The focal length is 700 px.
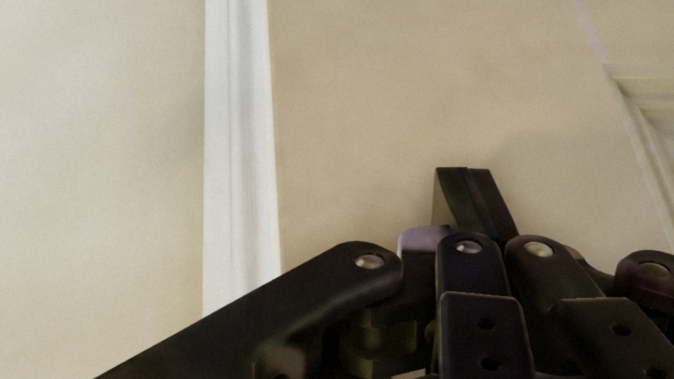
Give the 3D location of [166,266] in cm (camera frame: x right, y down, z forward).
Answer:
(-11.5, 5.2, 47.4)

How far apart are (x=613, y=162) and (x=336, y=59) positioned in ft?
0.271

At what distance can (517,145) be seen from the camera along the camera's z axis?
194 mm

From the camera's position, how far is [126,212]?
1.651 ft

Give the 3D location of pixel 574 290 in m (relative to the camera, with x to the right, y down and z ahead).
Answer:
(0.038, 0.016, 0.113)

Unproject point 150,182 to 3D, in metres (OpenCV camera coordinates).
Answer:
(-0.136, -0.005, 0.512)

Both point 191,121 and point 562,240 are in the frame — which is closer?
point 562,240

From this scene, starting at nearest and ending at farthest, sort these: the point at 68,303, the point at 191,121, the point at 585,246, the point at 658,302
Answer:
the point at 658,302 → the point at 585,246 → the point at 68,303 → the point at 191,121

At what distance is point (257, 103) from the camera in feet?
1.706

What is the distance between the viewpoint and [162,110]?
0.545 meters

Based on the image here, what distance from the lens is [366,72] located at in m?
0.201

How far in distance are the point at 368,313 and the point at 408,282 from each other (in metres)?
0.011

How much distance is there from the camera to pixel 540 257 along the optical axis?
0.404ft

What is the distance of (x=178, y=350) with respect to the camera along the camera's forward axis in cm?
9.6

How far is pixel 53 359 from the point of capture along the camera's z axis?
0.456 metres

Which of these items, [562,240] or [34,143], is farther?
[34,143]

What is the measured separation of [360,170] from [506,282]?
0.074 meters

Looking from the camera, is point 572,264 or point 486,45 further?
point 486,45

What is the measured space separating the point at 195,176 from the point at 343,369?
39.4 centimetres

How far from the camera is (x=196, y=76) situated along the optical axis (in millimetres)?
556

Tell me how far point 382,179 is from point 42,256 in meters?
0.389

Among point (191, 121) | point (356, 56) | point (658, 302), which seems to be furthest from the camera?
point (191, 121)

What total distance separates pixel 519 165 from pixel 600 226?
2.6 centimetres
